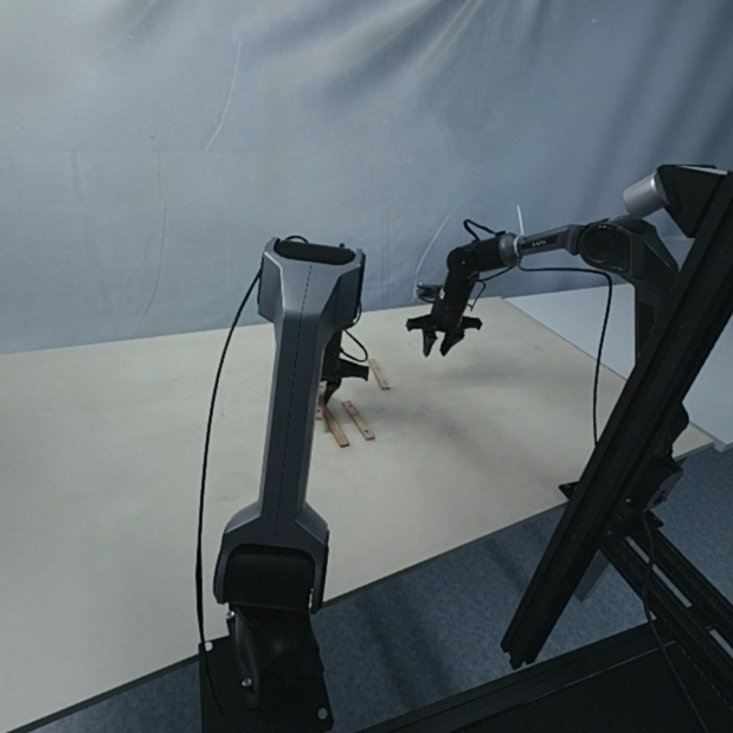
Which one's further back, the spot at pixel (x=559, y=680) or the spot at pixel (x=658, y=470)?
the spot at pixel (x=658, y=470)

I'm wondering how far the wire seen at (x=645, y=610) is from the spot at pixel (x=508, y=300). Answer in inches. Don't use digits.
thirty-eight inches

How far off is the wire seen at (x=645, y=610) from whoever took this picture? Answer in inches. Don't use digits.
twenty-five inches

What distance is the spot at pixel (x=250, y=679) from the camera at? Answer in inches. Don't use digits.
seventeen inches

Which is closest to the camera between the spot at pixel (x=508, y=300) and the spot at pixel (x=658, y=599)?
the spot at pixel (x=658, y=599)

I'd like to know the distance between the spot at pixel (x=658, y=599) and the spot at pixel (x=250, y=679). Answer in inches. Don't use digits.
twenty-two inches

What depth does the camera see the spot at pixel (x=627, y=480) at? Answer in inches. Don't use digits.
sixteen inches

